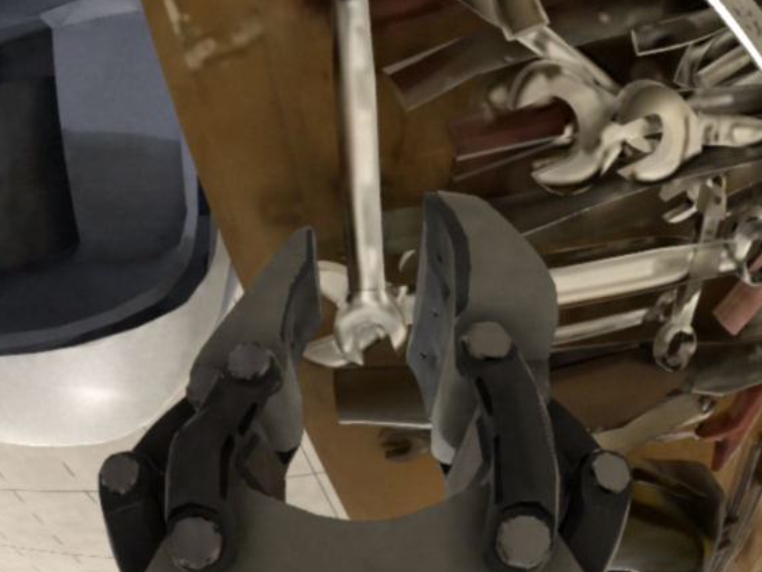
The silver wrench at (350, 136) sideways from the fingers: how far?
5 millimeters to the left
tcp to the silver wrench at (350, 136) along the approach axis, how far
[A] 25 millimeters [B] 45 millimeters
B
Which side of the fingers is the spot at (145, 39) on, and how far over?
[A] 181 millimeters to the right [B] 181 millimeters to the left
B
The spot at (145, 39): how far in front of the fingers, along the direction the hand points?
[A] 174 millimeters [B] 273 millimeters [C] 111 millimeters [D] 71 millimeters
B
